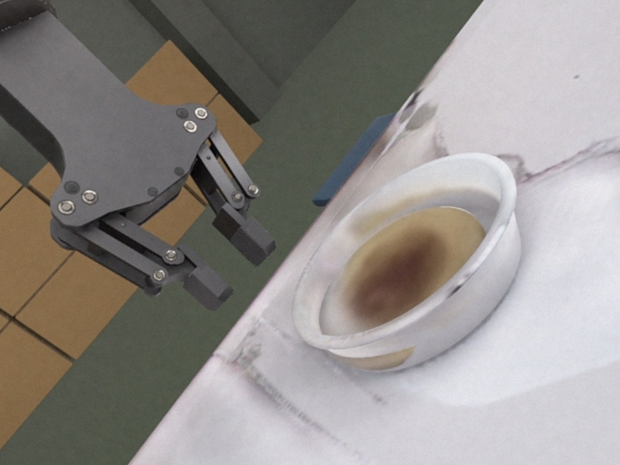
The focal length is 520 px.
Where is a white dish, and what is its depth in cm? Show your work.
Pixel: (471, 297)
Opposite edges: (315, 347), (516, 186)
Size in pixels = sqrt((516 - 315)^2 + (347 - 186)^2) = 258 px
Real size: about 11.0 cm
Distance = focal length * real size / size in pixels = 520 * 11.0 / 258 = 22.2 cm
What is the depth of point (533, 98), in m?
0.308
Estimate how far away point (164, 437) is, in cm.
34.3
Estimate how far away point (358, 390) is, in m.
0.243
